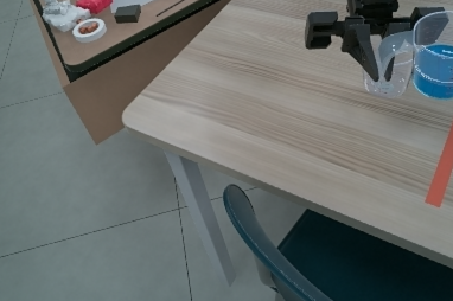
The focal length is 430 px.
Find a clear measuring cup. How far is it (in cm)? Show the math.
Location: (441, 50)
Edges: (429, 97), (441, 11)
Size in the image = √((441 - 429)² + (97 - 11)²) = 87 px
Actual size ≈ 11.3 cm
Distance from the camera = focal length · actual size / size in the image = 430 · 11.3 / 87 = 55.9 cm
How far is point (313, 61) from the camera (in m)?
0.822
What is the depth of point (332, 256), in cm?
84.0
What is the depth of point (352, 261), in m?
0.828
